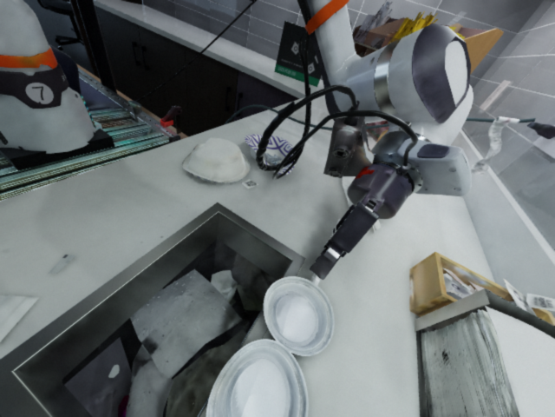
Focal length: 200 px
Measured from the camera, point column 6, row 274 is 216 mm away.
The scene depth at the upturned white paper bowl at column 228, row 161 is 405 mm.
The direct distance between the upturned white paper bowl at column 228, row 161 and point column 473, row 198 works out to 737 mm.
Between point column 29, row 322 and point column 305, row 184, the greater distance from the camera belongs to point column 305, row 184.
From the lens, point column 501, row 2 is about 1000 mm away.
